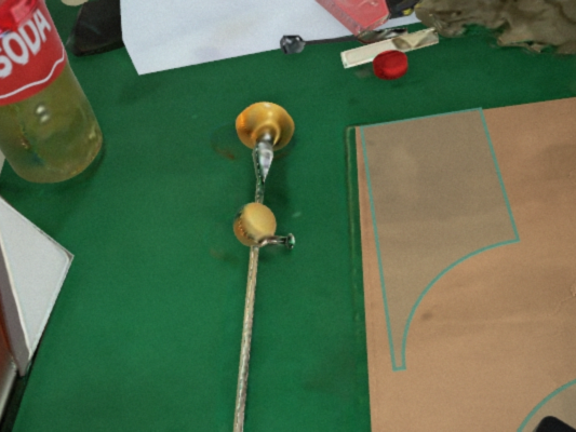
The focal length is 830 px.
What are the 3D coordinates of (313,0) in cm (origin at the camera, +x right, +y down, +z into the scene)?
(2.6, -21.6, 82.8)

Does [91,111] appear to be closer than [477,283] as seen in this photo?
No

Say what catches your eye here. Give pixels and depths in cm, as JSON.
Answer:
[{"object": "clear glass offcut", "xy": [446, 190], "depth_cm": 62.2}, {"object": "brown plywood board", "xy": [507, 300], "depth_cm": 55.1}, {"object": "clear bottle", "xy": [24, 50], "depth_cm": 60.8}, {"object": "small cream bar", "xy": [416, 40], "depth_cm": 74.1}]

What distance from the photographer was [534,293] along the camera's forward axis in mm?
551

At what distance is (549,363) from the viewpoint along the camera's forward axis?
0.52m

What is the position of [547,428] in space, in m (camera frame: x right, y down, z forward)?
(0.093, 0.076, 0.298)

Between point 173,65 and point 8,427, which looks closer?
point 8,427

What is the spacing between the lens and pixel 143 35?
0.83 m

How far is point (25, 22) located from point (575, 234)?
16.55 inches

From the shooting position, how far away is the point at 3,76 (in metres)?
0.61

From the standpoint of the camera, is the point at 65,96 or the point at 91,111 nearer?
the point at 65,96

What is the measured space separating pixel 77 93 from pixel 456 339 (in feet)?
1.20

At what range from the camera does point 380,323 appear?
55.6 centimetres

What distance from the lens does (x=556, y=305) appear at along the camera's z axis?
54.2 cm

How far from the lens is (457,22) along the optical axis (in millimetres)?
750

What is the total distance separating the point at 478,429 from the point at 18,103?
410 mm

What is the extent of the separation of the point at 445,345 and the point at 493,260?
2.99 inches

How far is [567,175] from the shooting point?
61.4 centimetres
